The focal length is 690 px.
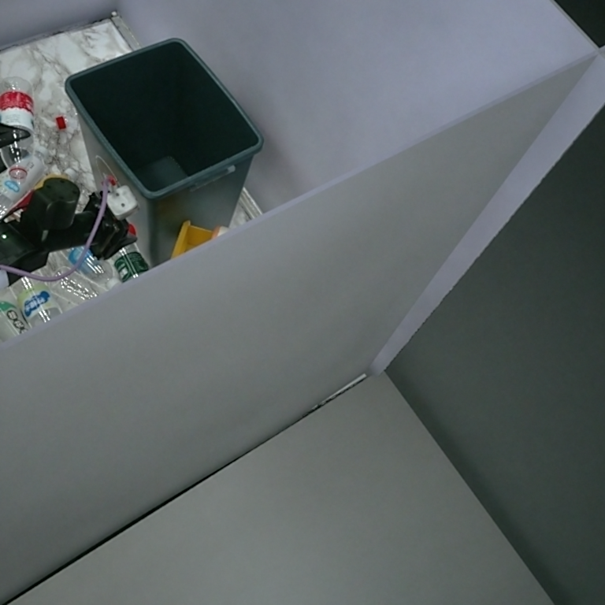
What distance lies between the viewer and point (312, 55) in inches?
47.34

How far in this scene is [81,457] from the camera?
79.3 cm

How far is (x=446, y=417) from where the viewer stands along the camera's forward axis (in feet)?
7.819

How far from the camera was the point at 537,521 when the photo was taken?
2280 millimetres

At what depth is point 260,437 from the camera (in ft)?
4.695

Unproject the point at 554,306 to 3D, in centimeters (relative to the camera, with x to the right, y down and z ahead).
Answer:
(97.4, 1.7, 267.4)

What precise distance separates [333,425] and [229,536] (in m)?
0.314

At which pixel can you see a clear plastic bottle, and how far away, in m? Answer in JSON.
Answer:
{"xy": [21, 94], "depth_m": 1.306}

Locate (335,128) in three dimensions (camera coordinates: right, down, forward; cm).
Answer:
(6.0, -31.3, 124.0)

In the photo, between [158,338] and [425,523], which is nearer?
[158,338]

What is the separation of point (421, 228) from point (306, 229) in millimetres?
278

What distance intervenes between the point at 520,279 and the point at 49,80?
1835 millimetres

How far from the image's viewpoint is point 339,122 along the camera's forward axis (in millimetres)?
1221

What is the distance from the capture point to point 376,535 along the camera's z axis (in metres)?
1.395

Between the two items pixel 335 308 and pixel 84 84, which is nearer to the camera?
pixel 335 308

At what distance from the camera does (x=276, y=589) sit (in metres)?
1.315

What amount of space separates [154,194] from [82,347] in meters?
0.723

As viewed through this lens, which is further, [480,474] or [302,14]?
[480,474]
